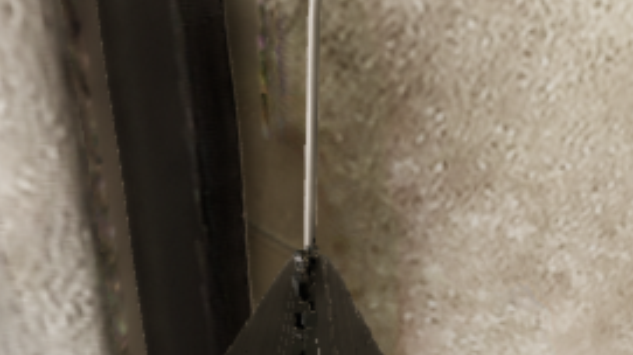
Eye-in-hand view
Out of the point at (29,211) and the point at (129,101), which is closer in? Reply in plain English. The point at (29,211) sits closer.
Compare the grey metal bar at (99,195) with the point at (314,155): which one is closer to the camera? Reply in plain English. The point at (314,155), by the look of it.
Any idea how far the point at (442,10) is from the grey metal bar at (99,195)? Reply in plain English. Straight line: 0.101 m.
